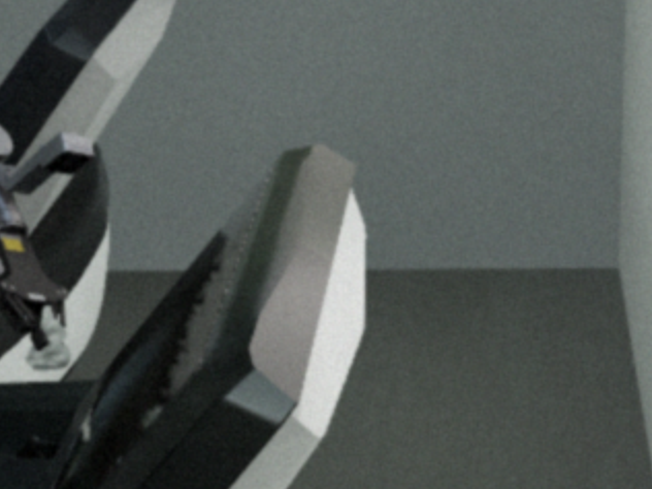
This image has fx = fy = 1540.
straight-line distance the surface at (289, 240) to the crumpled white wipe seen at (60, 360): 1.1 feet.
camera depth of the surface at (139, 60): 7.5 feet.
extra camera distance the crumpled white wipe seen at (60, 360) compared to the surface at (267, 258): 0.8 feet.
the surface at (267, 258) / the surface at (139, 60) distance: 3.1 feet.
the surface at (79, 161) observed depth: 5.6 feet.
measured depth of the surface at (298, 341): 4.3 feet.
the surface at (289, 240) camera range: 4.8 feet.
